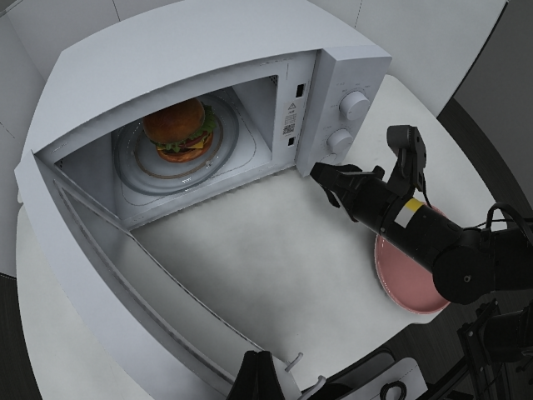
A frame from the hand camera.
lateral offset of the spot at pixel [125, 189] from the gripper fingers? Answer: 24.3 cm to the left
Is the spot at pixel [330, 309] located at the right of the gripper, in this picture? Answer: Yes
Is the spot at pixel [284, 18] leftward or rightward of the gripper? Answer: Right
The spot at pixel [284, 18]: how far in front of the fingers, along the direction the hand points? Answer: Approx. 24.2 cm
In the direction the fingers point, how far is the spot at pixel [125, 189] ahead of the jaws? Answer: Approx. 28.0 cm
wrist cam: the spot at pixel [284, 18] above or below the jaws' center line, how far Answer: 25.5 cm up
How far should the end effector advance along its axis to be level with the spot at pixel [330, 309]? Answer: Approx. 19.2 cm
